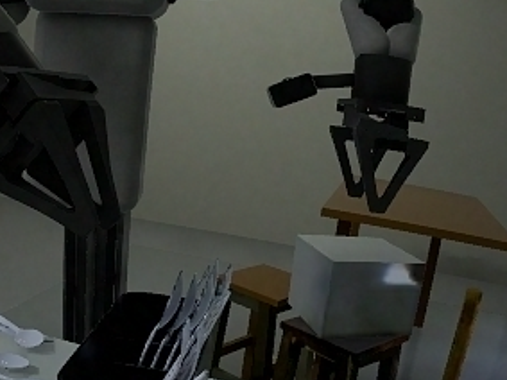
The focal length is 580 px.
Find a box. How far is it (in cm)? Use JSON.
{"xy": [366, 285], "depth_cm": 149.8}
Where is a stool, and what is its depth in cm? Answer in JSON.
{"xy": [339, 375], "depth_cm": 148.5}
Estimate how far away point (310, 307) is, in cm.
158.3
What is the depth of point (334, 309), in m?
1.497
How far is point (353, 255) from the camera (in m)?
1.522
